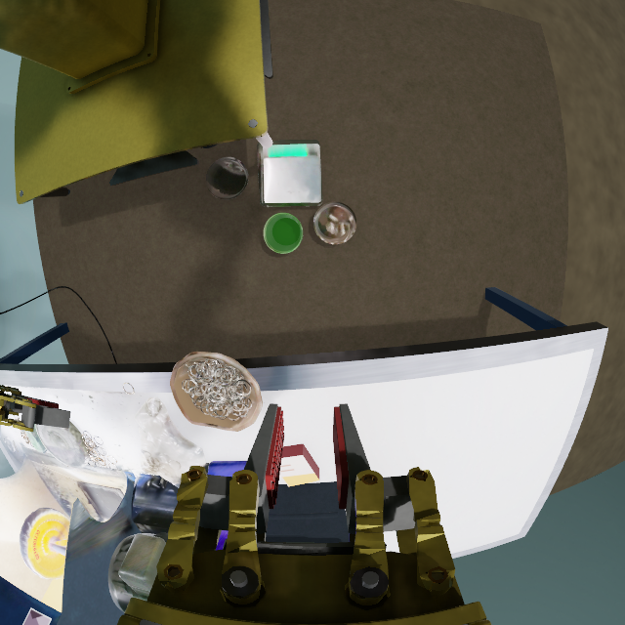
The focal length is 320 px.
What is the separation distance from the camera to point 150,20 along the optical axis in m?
0.30

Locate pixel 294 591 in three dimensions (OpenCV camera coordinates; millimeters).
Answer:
(-5, 78, 65)

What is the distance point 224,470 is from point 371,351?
10.63 inches

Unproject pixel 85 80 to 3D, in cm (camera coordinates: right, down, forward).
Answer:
(-36.7, -37.4, 32.8)

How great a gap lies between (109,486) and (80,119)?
0.71m

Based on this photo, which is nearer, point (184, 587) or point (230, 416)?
point (184, 587)

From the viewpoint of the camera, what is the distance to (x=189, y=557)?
0.230ft

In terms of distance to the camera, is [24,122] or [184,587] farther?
[24,122]

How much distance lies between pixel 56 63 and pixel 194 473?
1.811 ft

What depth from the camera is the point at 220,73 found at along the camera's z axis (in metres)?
0.35

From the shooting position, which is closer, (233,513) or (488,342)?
(233,513)

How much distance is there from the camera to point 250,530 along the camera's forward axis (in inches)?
3.34

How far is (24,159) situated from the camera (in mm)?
373

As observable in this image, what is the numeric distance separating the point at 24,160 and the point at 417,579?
73.1cm

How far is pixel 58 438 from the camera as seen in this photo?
1.368ft

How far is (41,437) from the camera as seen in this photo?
0.42 meters

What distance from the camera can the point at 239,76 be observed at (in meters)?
0.35
